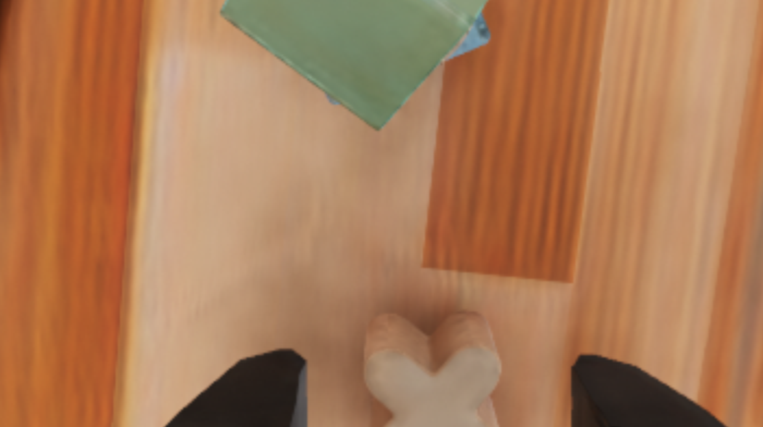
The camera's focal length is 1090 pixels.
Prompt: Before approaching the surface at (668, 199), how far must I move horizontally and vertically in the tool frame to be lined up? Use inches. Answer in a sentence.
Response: It's 1.9 inches to the right and 1.3 inches up in the gripper's frame.

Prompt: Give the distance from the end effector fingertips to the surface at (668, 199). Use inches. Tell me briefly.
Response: The fingertips are 2.7 inches from the surface at (668, 199).

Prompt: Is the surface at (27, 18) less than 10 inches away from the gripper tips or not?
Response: Yes

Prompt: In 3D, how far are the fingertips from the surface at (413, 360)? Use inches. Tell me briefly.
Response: The gap is 0.6 inches.

